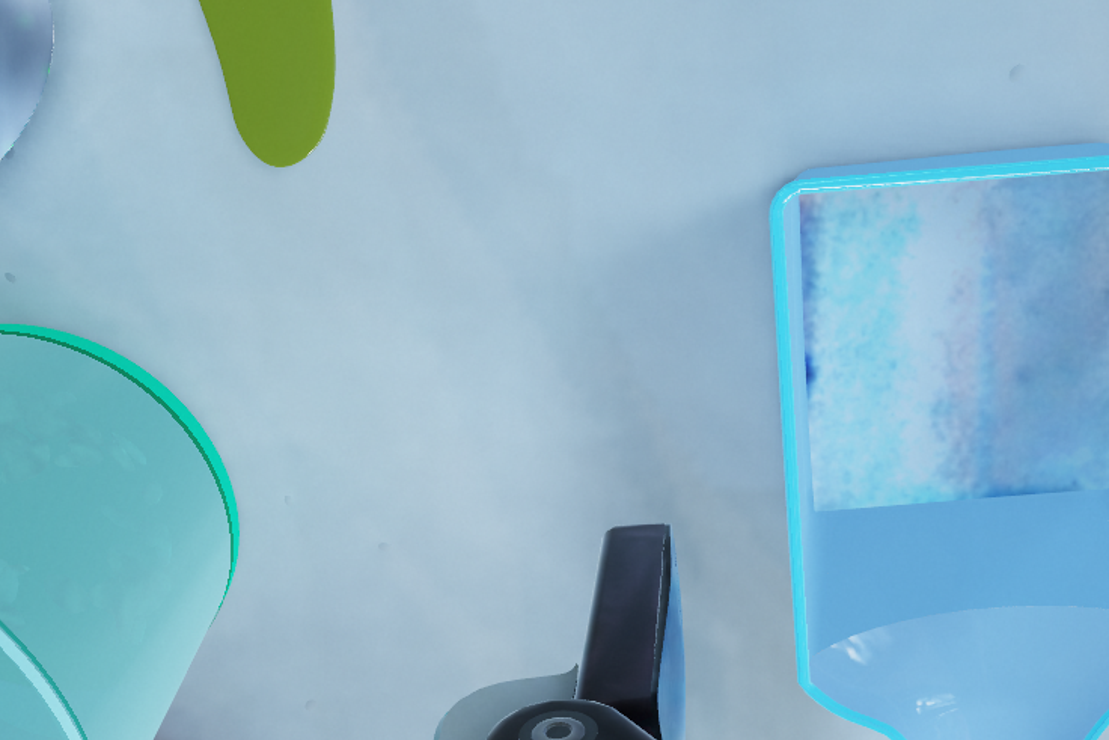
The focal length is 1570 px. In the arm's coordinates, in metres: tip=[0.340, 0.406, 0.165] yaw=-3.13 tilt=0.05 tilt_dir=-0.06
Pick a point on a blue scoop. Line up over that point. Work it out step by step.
Blue scoop: pixel (996, 448)
Going straight down, the gripper lands at: (961, 332)
Error right in the image ≈ 0.006 m
Error up in the image ≈ -0.020 m
Image right, in the arm's axes = (cos(yaw), sin(yaw)) = (cos(-3.13), sin(-3.13)) = (-1.000, -0.012)
Image up, in the arm's axes = (-sin(yaw), cos(yaw)) = (0.012, -1.000)
Move = error right × image right + error up × image up = 0.006 × (-1.000, -0.012) + (-0.020) × (0.012, -1.000) = (-0.006, 0.020) m
New position = tip + move = (0.340, 0.406) + (-0.006, 0.020) = (0.334, 0.426) m
Distance to move = √((-0.006)² + 0.020²) = 0.021 m
Lined up to begin with (within 0.02 m)? 0.021 ≥ 0.02, so no
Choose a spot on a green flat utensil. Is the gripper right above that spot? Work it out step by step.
Green flat utensil: pixel (294, 30)
Going straight down, the gripper lands at: (961, 332)
Error right in the image ≈ -0.096 m
Error up in the image ≈ 0.049 m
Image right, in the arm's axes = (cos(yaw), sin(yaw)) = (cos(-3.13), sin(-3.13)) = (-1.000, -0.012)
Image up, in the arm's axes = (-sin(yaw), cos(yaw)) = (0.012, -1.000)
Move = error right × image right + error up × image up = -0.096 × (-1.000, -0.012) + 0.049 × (0.012, -1.000) = (0.097, -0.048) m
New position = tip + move = (0.340, 0.406) + (0.097, -0.048) = (0.437, 0.358) m
Distance to move = √(0.097² + (-0.048)²) = 0.108 m
Lined up (within 0.02 m)? 0.108 ≥ 0.02, so no
